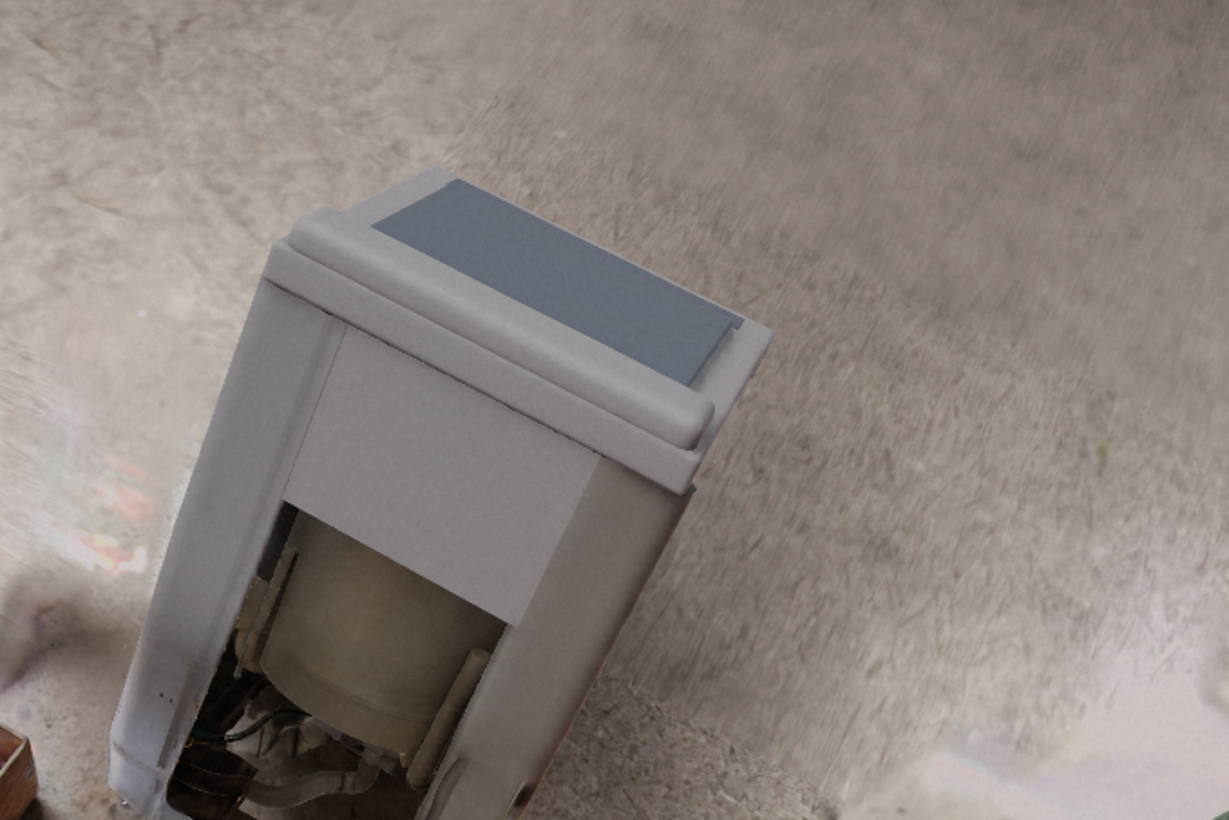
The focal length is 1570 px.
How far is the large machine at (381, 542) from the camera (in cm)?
199.9
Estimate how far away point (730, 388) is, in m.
2.020
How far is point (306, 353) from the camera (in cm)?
193.2
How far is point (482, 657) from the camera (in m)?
2.140
